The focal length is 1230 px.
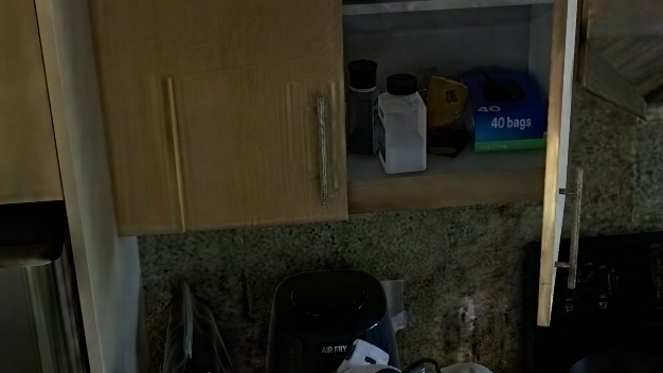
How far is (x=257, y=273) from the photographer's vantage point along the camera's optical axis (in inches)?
101.49

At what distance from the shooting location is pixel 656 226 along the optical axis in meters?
2.615

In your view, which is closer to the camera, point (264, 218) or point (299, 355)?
point (264, 218)

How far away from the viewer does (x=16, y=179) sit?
168.3 centimetres

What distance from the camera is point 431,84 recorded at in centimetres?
228.0

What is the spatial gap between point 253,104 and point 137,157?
0.220m

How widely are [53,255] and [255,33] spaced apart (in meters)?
0.550

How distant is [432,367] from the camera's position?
2.734 metres

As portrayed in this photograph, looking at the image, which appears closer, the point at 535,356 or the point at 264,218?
the point at 264,218

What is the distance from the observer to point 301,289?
245.8 cm

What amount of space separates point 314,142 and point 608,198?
0.770m

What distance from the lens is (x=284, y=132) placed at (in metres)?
2.108

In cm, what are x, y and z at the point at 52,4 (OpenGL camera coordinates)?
(-35.7, 23.3, -158.6)

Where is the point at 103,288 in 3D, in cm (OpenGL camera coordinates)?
(-35.1, -15.7, -190.8)

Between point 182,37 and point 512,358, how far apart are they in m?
1.163

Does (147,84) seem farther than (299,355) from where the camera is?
No

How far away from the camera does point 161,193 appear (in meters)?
2.141

